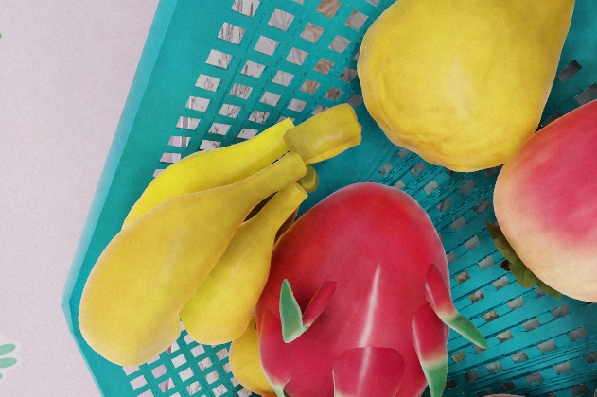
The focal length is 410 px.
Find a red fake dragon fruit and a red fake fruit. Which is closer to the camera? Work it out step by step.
Red fake dragon fruit: pixel (357, 265), depth ≈ 14.9 cm
Red fake fruit: pixel (558, 221), depth ≈ 12.2 cm
Compare the depths: 12.2 < 14.9
Closer to the camera: red fake fruit
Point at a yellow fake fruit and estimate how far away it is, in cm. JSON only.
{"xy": [457, 43], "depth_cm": 11.6}
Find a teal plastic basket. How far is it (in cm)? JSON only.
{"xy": [201, 10], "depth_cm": 12.8}
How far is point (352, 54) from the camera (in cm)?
16.6
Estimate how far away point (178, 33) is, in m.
0.131
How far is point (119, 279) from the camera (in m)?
0.137
